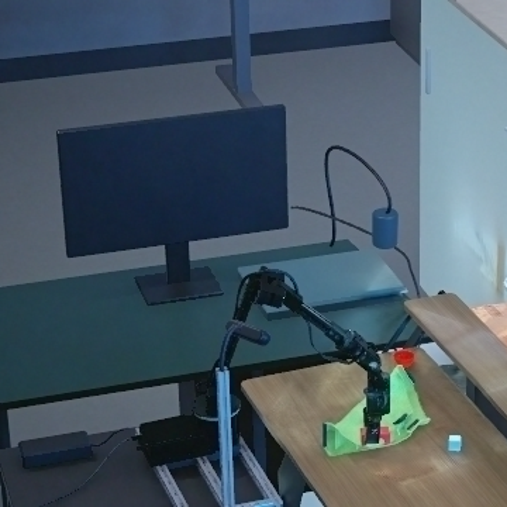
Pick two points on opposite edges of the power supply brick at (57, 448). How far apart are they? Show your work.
True span ~ 14.2 cm
Opposite edges: (19, 455), (91, 443)
Apparent span = sqrt((91 - 19)**2 + (455 - 443)**2) = 73 px
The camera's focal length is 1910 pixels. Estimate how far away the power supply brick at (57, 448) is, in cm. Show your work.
Distance from the camera = focal length * true span / apparent span = 1910 * 14.2 / 73 = 371.5 cm
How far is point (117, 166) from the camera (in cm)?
457.5
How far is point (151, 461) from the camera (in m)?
3.771
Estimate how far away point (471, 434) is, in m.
3.977
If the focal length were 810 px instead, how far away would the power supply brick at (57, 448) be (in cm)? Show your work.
Distance from the camera = focal length * true span / apparent span = 810 * 14.2 / 73 = 157.6 cm
